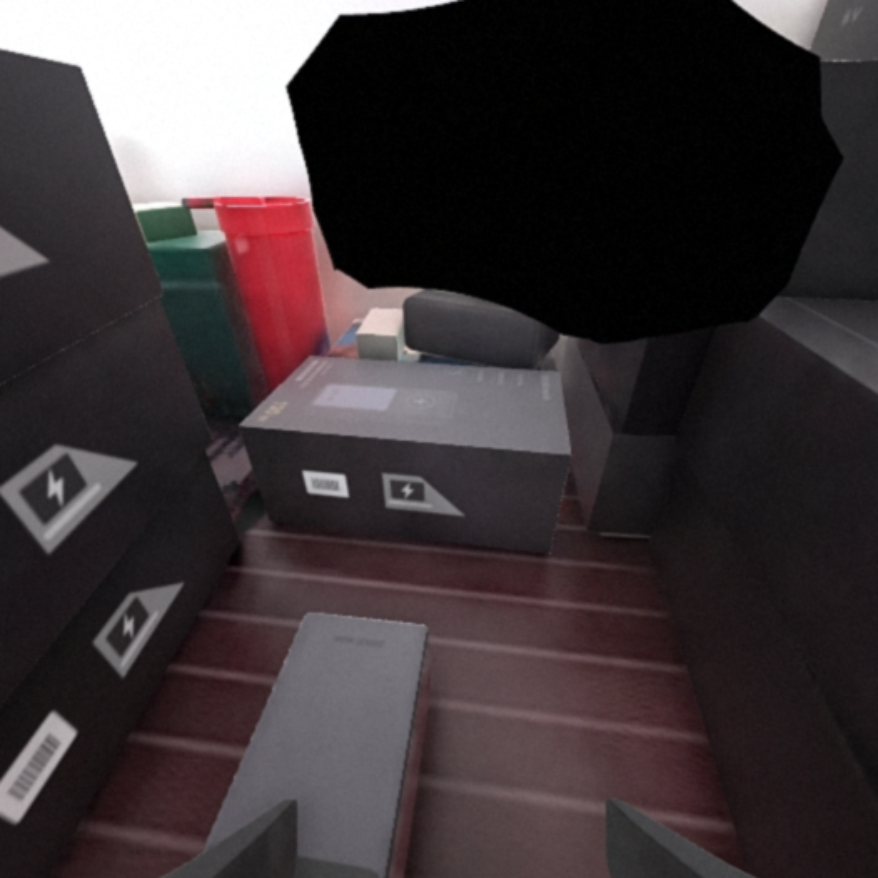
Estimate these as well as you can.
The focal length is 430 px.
Is the small white block at <386, 329> leftwards compared to the claw? Return a boolean.

true

10 cm forward along the gripper axis — would that still leave it short of the small white block at <386, 329>? Return a boolean.

true

Give the end-effector-frame move to the low black box at <373, 441>, all three parts.

left 3.9 cm, up 9.6 cm and forward 13.8 cm

30 cm forward along the gripper axis — would that still leave it short of the red container at <279, 262>? Return a boolean.

false

